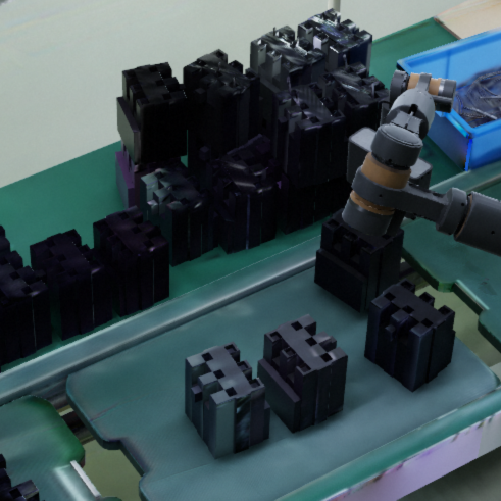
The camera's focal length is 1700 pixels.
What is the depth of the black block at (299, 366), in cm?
270.4
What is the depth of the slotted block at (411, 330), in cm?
279.4
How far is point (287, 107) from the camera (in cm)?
280.1
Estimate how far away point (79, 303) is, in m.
2.721
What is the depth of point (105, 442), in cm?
261.6
